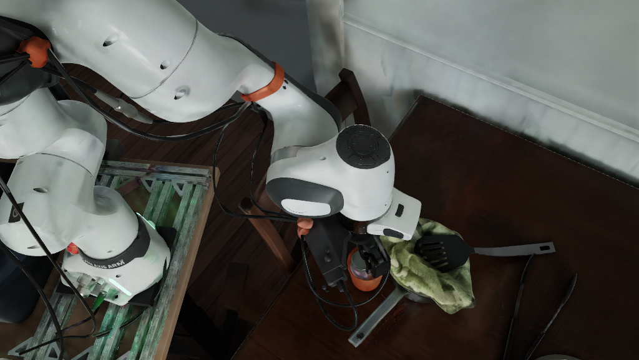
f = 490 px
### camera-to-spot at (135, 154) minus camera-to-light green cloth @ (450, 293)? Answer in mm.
1303 mm

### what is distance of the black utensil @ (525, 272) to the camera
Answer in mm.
996 mm

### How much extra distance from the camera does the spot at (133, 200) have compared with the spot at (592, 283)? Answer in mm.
164 mm

